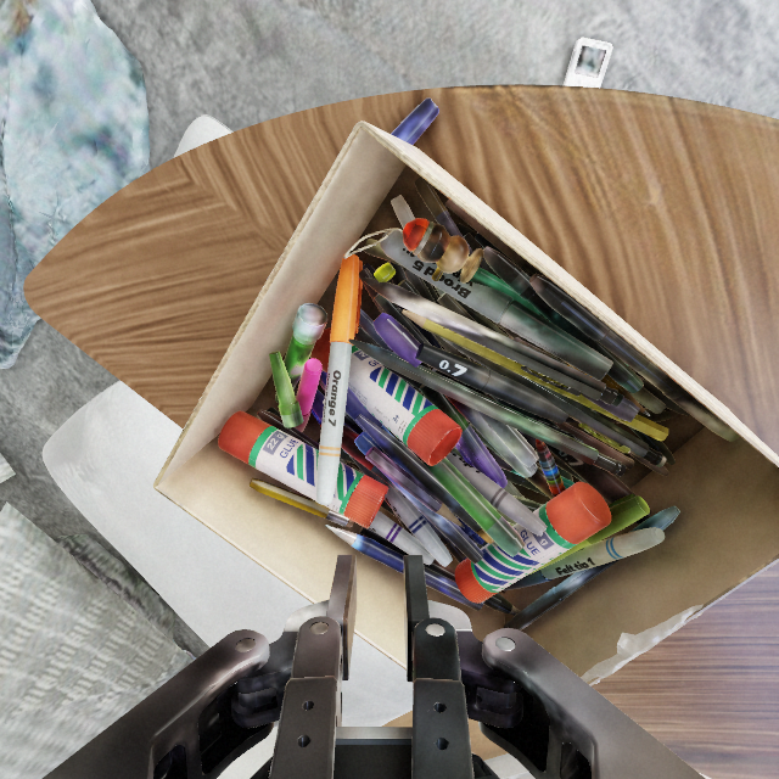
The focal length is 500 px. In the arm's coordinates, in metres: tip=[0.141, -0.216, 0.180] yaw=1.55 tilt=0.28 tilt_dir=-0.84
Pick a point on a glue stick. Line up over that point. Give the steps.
Glue stick: at (256, 441)
Where the gripper would land: (418, 455)
Error right in the image ≈ -0.093 m
Error up in the image ≈ -0.002 m
Image right, in the arm's axes = (cos(yaw), sin(yaw)) = (cos(1.55), sin(1.55)) = (0.021, 1.000)
Image up, in the arm's axes = (-sin(yaw), cos(yaw)) = (-1.000, 0.021)
Move = error right * image right + error up * image up = -0.093 * (0.021, 1.000) + (-0.002) * (-1.000, 0.021) = (0.000, -0.093) m
Target = tip + move = (0.141, -0.216) + (0.000, -0.093) = (0.141, -0.309) m
Distance to move = sqrt(0.000^2 + (-0.093)^2) = 0.093 m
Lined up before the move (within 0.02 m)? 0.093 >= 0.02, so no
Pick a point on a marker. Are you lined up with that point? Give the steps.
Marker: at (334, 453)
Where the gripper would land: (418, 455)
Error right in the image ≈ -0.043 m
Error up in the image ≈ 0.003 m
Image right, in the arm's axes = (cos(yaw), sin(yaw)) = (cos(1.55), sin(1.55)) = (0.021, 1.000)
Image up, in the arm's axes = (-sin(yaw), cos(yaw)) = (-1.000, 0.021)
Move = error right * image right + error up * image up = -0.043 * (0.021, 1.000) + 0.003 * (-1.000, 0.021) = (-0.004, -0.043) m
Target = tip + move = (0.141, -0.216) + (-0.004, -0.043) = (0.137, -0.259) m
Distance to move = sqrt((-0.004)^2 + (-0.043)^2) = 0.043 m
Lined up (within 0.02 m)? 0.043 >= 0.02, so no
